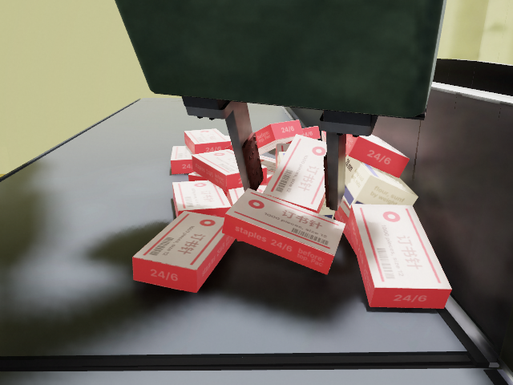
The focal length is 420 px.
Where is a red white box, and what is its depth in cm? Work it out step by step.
Pixel: (250, 218)
Edge pixels: (229, 209), (336, 249)
Apparent size = √((336 − 229)² + (249 − 209)²) = 114 px
Actual size ≈ 6.8 cm
Distance = focal length × actual size ÷ apparent size = 420 × 6.8 ÷ 114 = 25.1 cm
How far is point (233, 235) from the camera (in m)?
0.257
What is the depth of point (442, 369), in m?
0.176
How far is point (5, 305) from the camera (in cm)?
21.2
